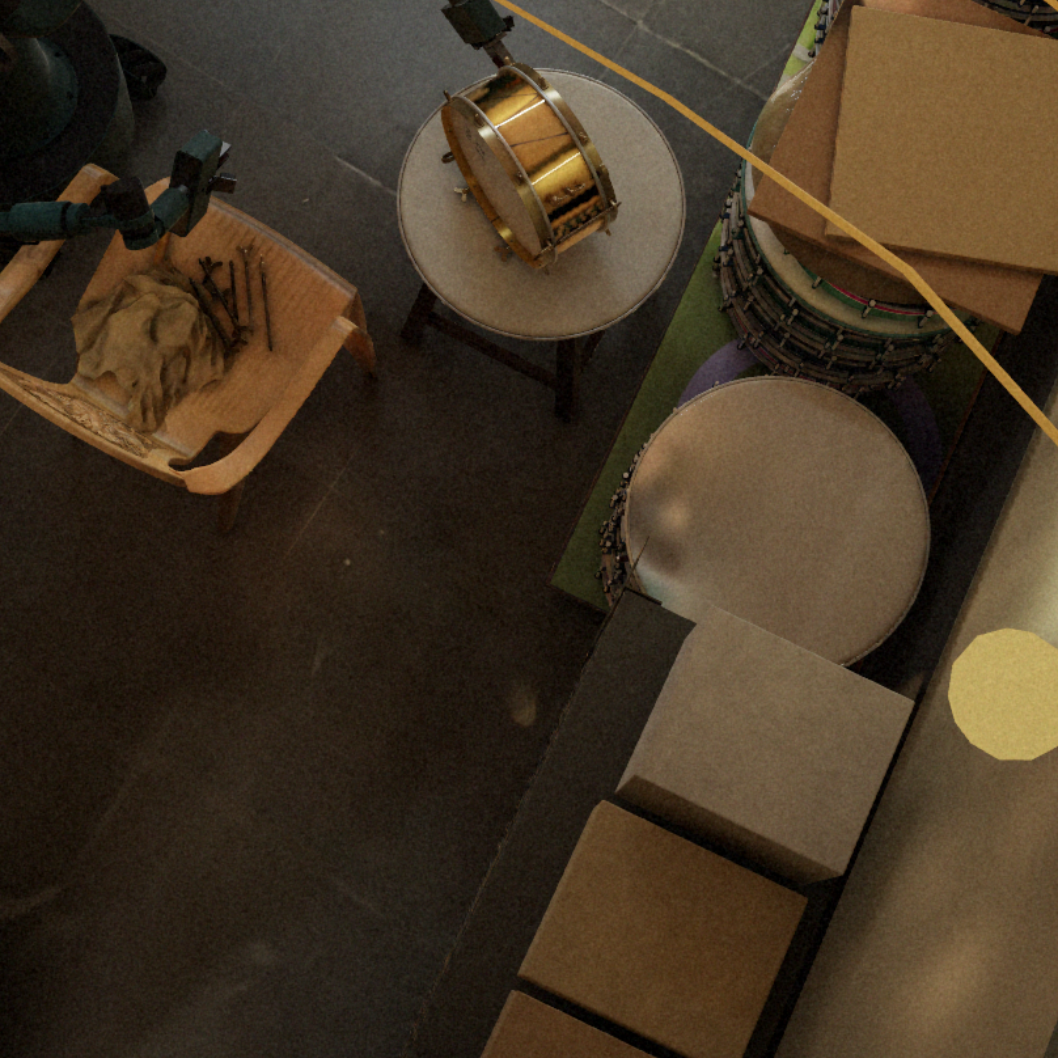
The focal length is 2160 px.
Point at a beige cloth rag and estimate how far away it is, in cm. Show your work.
Position in the image: (152, 318)
Opposite edges: (110, 294), (187, 396)
Size in pixels = √((187 − 110)² + (396 − 294)²) = 128 px
True size ≈ 21.9 cm
Distance = focal length × true size ÷ size in pixels = 2160 × 21.9 ÷ 128 = 369.6 cm
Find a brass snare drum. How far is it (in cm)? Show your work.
Position in the image: (520, 132)
Opposite edges: (472, 90), (583, 238)
Size in pixels = √((583 − 472)² + (238 − 90)²) = 185 px
True size ≈ 29.9 cm
Distance = focal length × true size ÷ size in pixels = 2160 × 29.9 ÷ 185 = 349.1 cm
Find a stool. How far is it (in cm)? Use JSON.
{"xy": [571, 365], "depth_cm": 388.8}
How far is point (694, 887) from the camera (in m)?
2.909
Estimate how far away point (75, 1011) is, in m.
3.733
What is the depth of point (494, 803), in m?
3.908
